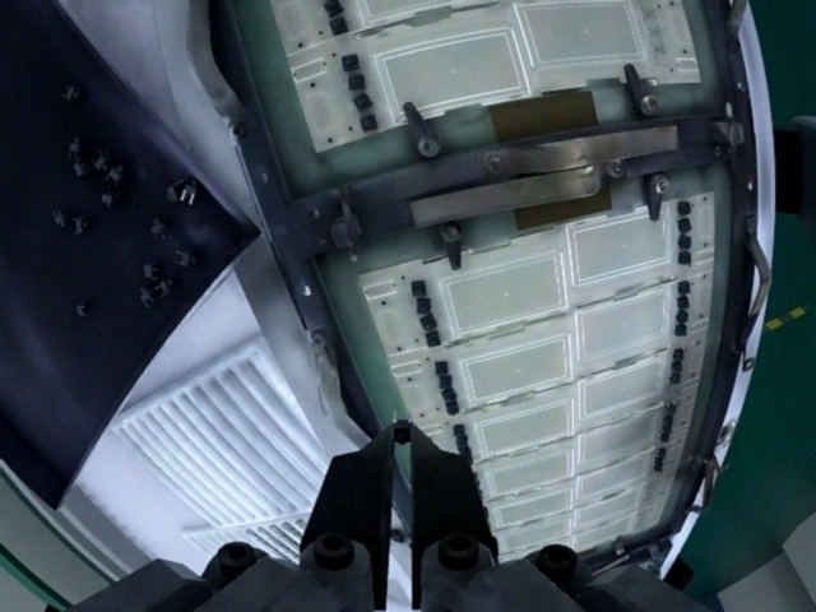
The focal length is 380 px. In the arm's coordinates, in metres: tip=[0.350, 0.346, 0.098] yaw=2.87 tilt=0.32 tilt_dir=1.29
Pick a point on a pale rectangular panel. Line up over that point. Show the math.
Pale rectangular panel: at (420, 370)
Spot straight below the gripper: (404, 325)
Offset right in the picture: about 0.008 m
Offset up in the picture: about -0.025 m
Picture right, in the arm's axes = (cos(yaw), sin(yaw)) = (cos(2.87), sin(2.87)) = (-0.963, 0.268)
Picture up, in the arm's axes = (-sin(yaw), cos(yaw)) = (-0.268, -0.963)
Move = offset right * picture right + offset up * picture up = 0.008 * (-0.963, 0.268) + (-0.025) * (-0.268, -0.963) = (-0.001, 0.026) m
Goal = tip + move = (0.350, 0.346) + (-0.001, 0.026) = (0.349, 0.372) m
Distance to move = sqrt((-0.001)^2 + 0.026^2) = 0.026 m
Lined up before the move (within 0.02 m)? 0.026 >= 0.02, so no
